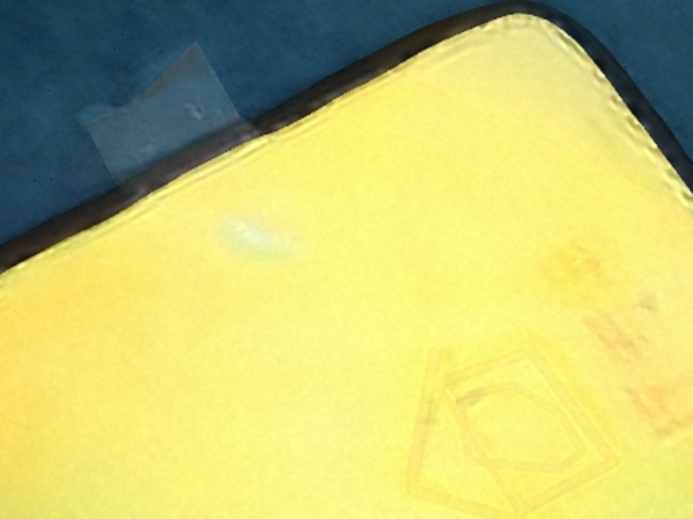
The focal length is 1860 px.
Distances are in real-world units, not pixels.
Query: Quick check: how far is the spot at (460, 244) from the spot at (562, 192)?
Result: Approximately 4.3 centimeters
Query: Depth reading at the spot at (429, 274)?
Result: Approximately 65.5 centimeters
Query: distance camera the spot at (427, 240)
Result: Approximately 66.1 centimeters
